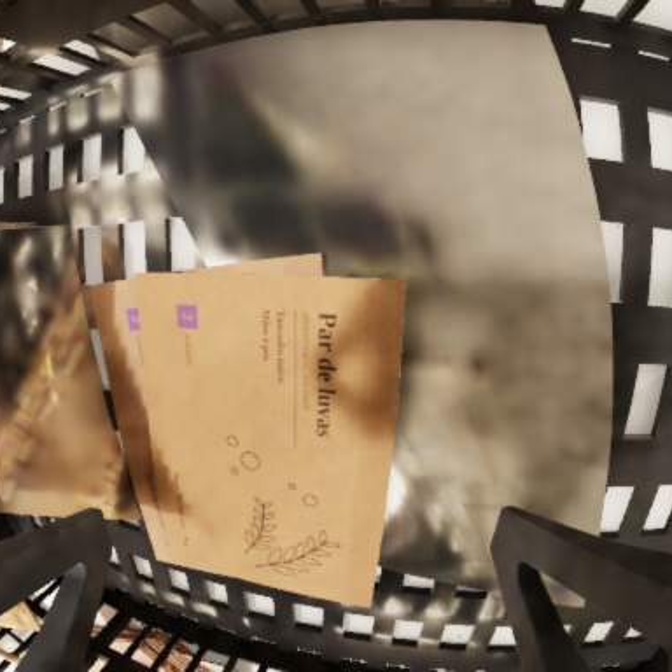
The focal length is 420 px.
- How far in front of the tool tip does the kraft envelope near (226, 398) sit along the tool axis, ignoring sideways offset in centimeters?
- 10.2 cm
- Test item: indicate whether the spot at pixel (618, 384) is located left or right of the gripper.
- right
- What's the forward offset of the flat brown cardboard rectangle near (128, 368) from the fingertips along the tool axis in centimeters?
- 12.3 cm
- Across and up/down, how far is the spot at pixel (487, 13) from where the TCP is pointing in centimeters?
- 7.1 cm right and 15.8 cm up
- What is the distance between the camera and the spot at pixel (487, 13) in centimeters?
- 11.5 cm
